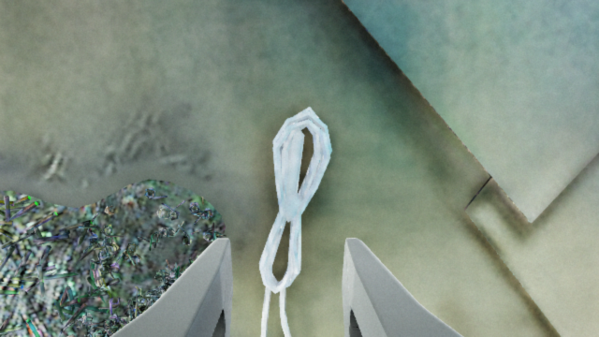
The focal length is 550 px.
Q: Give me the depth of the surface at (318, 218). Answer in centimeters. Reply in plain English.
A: It's roughly 15.7 centimetres from the lens.
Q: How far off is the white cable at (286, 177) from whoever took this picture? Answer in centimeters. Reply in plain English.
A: Its depth is about 14.9 centimetres.
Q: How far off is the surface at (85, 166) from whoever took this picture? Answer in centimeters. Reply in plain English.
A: Looks like 15.1 centimetres.
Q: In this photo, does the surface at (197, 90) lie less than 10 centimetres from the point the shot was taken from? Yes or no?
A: No.
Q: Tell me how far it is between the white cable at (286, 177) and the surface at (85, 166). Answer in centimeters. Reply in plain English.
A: They're about 5.6 centimetres apart.
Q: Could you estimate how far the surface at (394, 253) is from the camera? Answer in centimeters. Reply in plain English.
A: 16.0 centimetres or so.
